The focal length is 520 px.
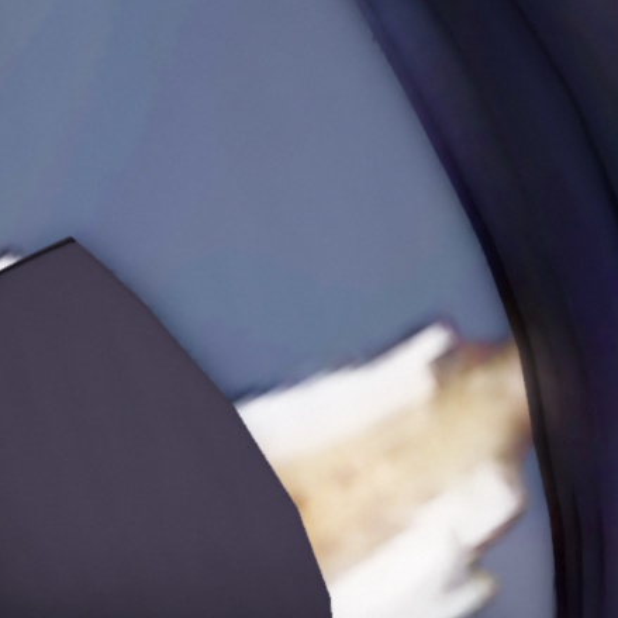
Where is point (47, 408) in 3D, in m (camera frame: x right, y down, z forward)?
(-0.062, 0.022, 0.111)

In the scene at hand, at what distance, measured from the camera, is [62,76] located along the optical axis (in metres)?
0.112

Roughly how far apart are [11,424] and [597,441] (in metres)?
0.137

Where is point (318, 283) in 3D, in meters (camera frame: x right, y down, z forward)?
(0.002, -0.006, 0.115)

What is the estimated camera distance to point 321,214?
0.374 feet

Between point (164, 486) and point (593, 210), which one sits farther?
point (164, 486)

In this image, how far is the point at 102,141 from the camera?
11.3 centimetres

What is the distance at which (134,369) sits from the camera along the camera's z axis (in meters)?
0.111

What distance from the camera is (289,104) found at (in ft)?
0.370

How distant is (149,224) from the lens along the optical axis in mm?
114

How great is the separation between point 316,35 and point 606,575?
14.4 cm

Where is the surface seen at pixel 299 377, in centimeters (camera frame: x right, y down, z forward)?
(-0.2, 1.5, 11.6)

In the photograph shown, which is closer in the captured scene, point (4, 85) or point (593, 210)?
point (593, 210)

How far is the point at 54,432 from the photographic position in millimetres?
112

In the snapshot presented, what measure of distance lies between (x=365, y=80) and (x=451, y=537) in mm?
112

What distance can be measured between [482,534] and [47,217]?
133mm

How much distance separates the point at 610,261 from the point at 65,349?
0.380ft

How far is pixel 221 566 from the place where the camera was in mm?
113

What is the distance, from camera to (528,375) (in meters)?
0.113

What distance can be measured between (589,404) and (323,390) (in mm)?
59
